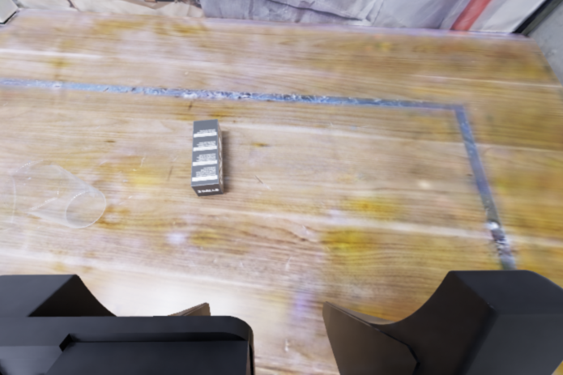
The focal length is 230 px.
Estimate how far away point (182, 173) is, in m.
0.408
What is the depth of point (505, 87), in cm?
48.2
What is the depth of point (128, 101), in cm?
48.2
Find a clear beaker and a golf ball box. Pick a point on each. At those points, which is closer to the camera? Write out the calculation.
Clear beaker: pixel (78, 209), depth ≈ 33.3 cm
Golf ball box: pixel (207, 151), depth ≈ 37.7 cm
Depths: 33.3 < 37.7
Closer to the camera: clear beaker
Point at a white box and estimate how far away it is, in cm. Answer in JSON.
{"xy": [0, 6], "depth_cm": 58.7}
